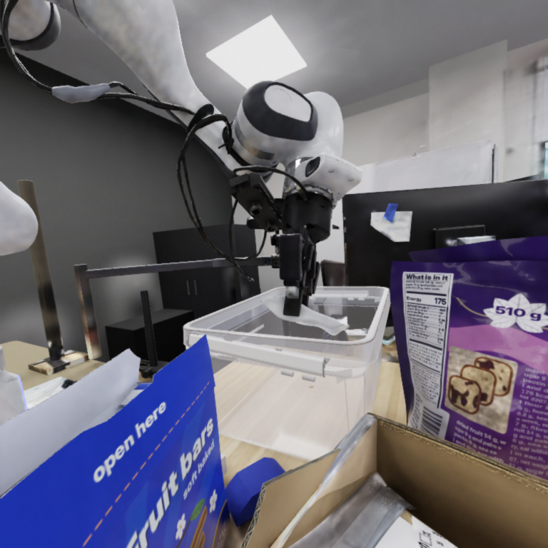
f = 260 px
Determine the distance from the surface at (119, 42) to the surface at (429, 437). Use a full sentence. From the surface at (119, 42) to the surface at (429, 437) it is 0.539m.
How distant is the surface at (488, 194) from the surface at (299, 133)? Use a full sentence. The segment joining the surface at (299, 133) and the surface at (488, 194) has a length of 0.559m.
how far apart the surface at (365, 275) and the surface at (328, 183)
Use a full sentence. The direct distance between the surface at (365, 275) and the surface at (328, 183) works out to 0.352m.
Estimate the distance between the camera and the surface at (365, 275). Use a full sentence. The distance between the lens and the surface at (365, 275) is 0.649m.
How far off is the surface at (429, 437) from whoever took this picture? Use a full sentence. In this image, the depth of the surface at (429, 437) is roughly 0.178m.
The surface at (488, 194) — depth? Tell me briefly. The surface at (488, 194) is at a depth of 0.641m.
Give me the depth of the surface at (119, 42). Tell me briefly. The camera depth at the surface at (119, 42) is 0.342m.
